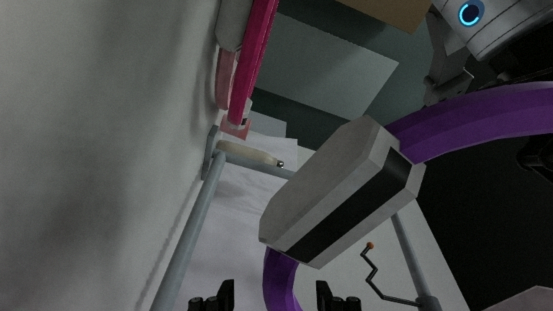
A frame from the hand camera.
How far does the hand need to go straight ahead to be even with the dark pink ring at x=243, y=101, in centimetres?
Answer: ~13.5 centimetres
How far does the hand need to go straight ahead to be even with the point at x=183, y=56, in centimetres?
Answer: ~2.2 centimetres
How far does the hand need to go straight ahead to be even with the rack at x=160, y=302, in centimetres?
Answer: ~14.3 centimetres
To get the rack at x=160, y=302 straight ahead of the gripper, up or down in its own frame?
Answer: down
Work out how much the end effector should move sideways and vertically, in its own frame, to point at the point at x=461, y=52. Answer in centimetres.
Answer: right: 18.7 centimetres; up: 20.7 centimetres
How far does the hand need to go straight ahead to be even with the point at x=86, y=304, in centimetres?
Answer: ~0.6 centimetres
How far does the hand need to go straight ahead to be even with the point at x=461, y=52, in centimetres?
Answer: ~4.1 centimetres
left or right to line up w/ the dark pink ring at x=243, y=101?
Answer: left
